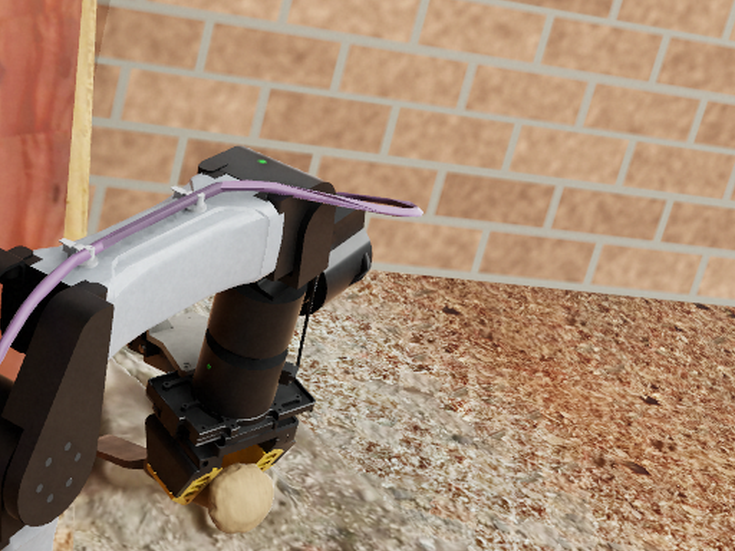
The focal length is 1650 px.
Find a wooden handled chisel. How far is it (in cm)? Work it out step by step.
Position in the image: (247, 490)
Edge pixels: (215, 523), (262, 472)
Size in the image = sqrt((262 - 215)^2 + (523 - 472)^2) = 69 px
Actual size ≈ 4.8 cm
Depth = focal length * actual size / size in the image = 1650 * 4.8 / 69 = 114.8 cm
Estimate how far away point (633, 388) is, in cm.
271.9
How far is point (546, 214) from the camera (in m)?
3.01
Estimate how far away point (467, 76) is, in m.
2.85
